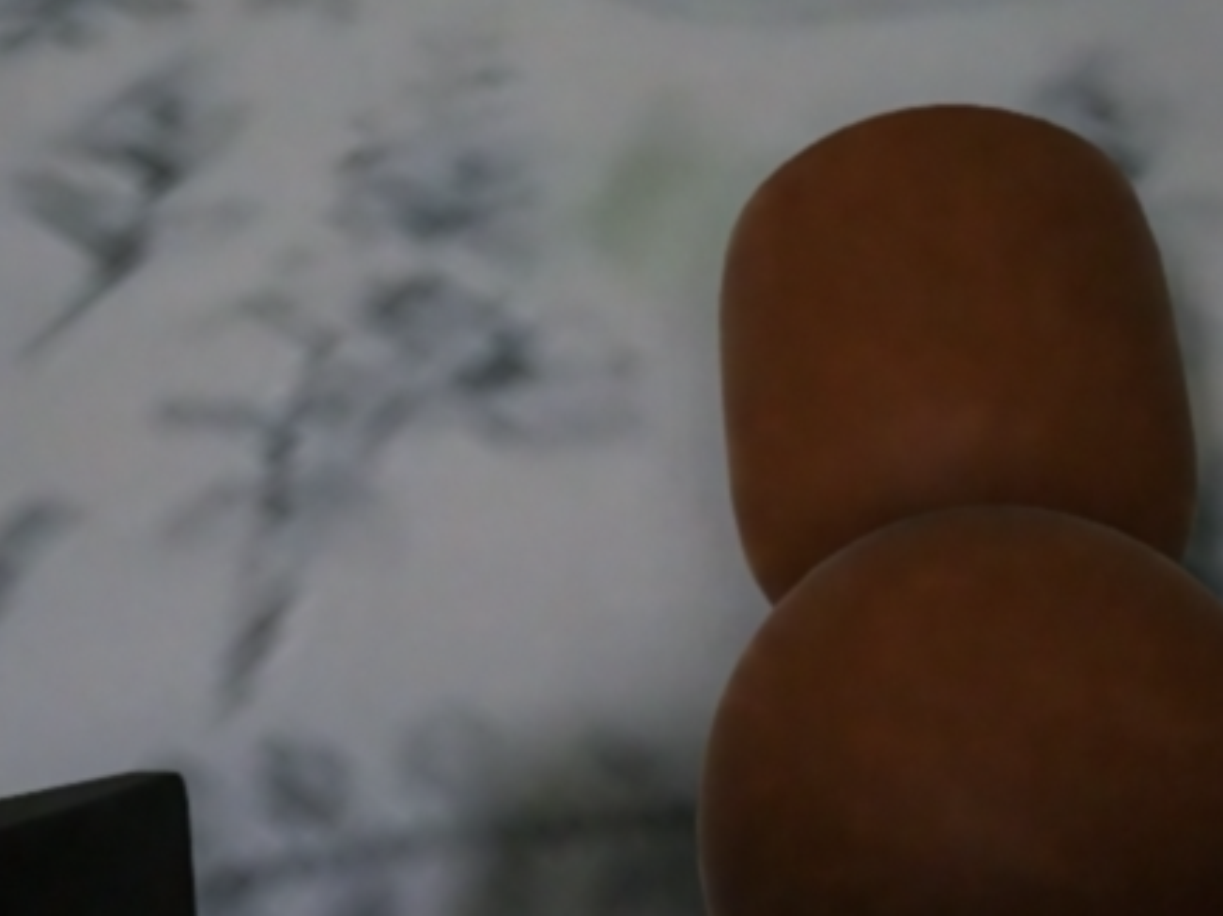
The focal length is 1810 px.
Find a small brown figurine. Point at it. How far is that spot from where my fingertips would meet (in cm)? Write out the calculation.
Where the fingertips would meet: at (954, 894), depth ≈ 9.1 cm
Small brown figurine: at (1052, 872), depth ≈ 8.7 cm
Ahead = object depth - fingertip depth = 8.7 - 9.1 = -0.4 cm
Right of the fingertips ≈ 0.4 cm
Down from the fingertips ≈ -0.2 cm
Total distance = √(ahead² + right² + down²) = √((-0.4)² + 0.4² + (-0.2)²) = 0.6 cm
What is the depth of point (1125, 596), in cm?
9.6
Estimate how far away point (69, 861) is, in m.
0.070
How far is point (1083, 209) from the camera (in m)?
0.118
